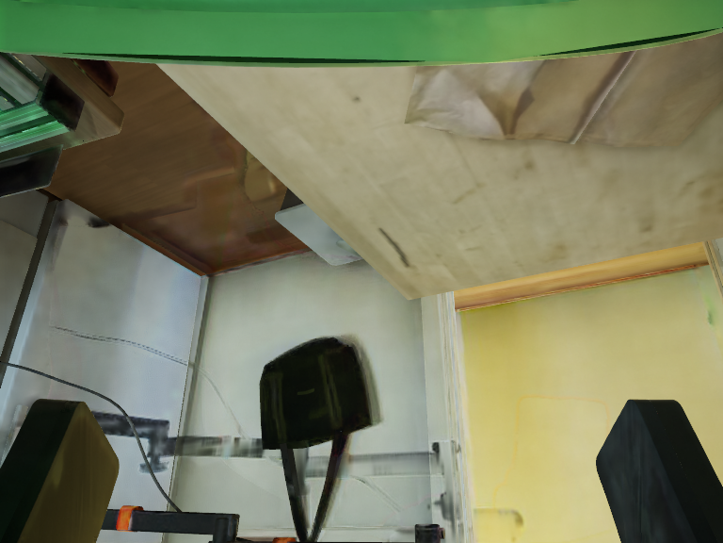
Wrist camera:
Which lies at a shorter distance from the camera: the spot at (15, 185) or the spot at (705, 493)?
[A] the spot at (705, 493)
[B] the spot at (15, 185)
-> A
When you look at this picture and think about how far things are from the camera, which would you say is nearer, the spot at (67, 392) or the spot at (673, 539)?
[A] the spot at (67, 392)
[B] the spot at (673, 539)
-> B
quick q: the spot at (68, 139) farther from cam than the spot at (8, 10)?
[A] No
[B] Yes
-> B
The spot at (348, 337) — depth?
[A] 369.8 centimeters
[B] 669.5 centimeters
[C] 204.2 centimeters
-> C
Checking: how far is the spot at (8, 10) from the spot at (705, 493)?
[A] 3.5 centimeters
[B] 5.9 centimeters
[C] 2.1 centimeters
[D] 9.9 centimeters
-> D
